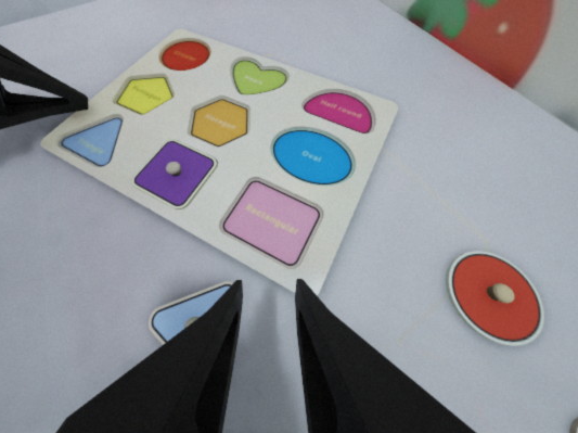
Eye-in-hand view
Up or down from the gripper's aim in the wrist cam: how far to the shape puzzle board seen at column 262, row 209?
Moving 1.1 cm up aligns it.
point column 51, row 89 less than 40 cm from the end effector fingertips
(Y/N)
Y
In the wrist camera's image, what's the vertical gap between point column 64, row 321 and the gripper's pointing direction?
Should be 5.3 cm down.
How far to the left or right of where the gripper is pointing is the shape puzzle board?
Approximately 0.7 cm to the left.
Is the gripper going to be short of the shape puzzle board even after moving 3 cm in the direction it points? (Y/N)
Y
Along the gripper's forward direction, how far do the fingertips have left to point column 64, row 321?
Close to 1.7 cm.
